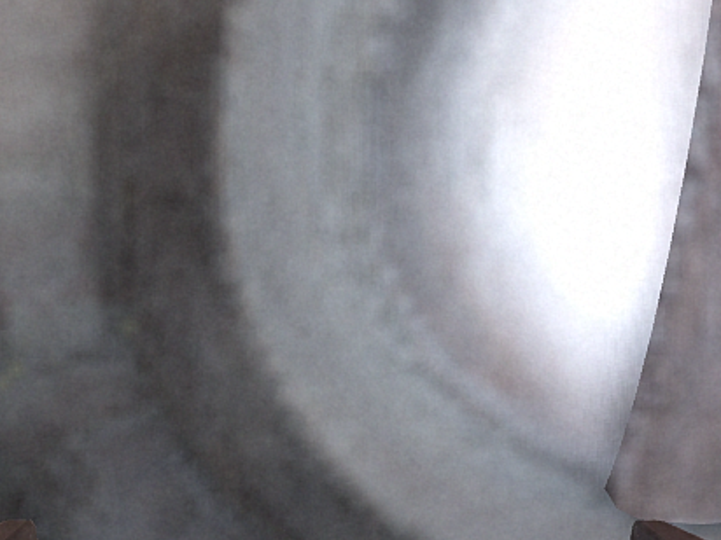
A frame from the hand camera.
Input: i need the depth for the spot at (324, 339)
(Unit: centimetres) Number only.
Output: 18.2
